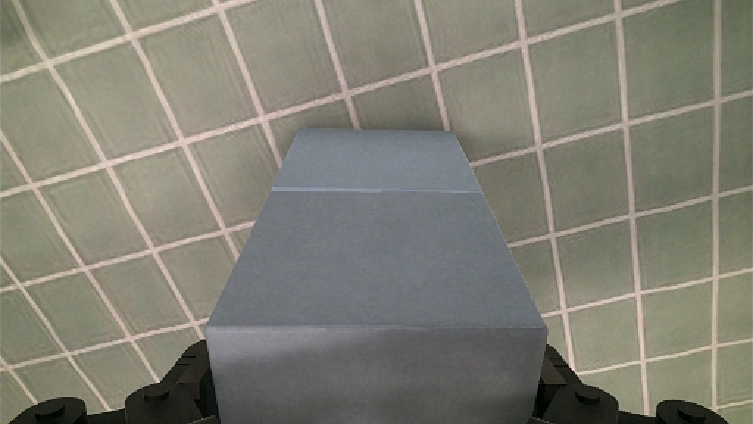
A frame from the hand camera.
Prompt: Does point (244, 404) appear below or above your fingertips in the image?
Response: below

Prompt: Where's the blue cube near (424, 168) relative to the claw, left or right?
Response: right

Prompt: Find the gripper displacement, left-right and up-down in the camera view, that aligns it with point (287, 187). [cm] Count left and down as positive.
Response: [2.8, -4.7]

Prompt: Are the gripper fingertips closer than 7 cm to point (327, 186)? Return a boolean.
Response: true

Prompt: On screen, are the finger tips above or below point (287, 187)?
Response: below

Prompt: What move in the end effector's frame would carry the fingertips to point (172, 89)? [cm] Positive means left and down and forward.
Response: [8.7, -8.2, 8.4]

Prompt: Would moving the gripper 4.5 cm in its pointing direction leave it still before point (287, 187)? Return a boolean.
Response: false

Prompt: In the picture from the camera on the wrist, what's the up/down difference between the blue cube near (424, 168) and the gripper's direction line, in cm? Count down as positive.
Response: -5.1

